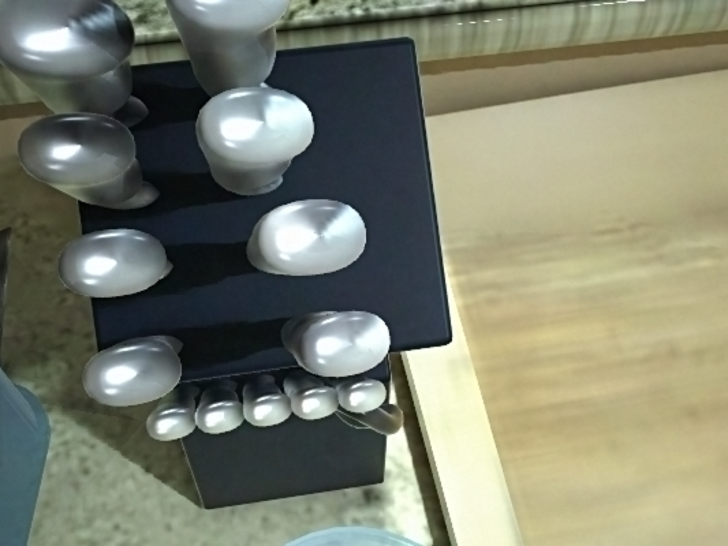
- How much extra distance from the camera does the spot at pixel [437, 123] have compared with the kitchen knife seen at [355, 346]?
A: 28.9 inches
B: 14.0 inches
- B
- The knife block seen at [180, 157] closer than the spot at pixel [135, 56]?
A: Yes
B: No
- A
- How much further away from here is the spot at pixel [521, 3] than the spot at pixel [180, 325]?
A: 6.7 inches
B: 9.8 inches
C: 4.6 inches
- A
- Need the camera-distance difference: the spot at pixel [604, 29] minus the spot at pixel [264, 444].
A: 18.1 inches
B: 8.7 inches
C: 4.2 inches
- C
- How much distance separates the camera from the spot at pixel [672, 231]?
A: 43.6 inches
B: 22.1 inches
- B
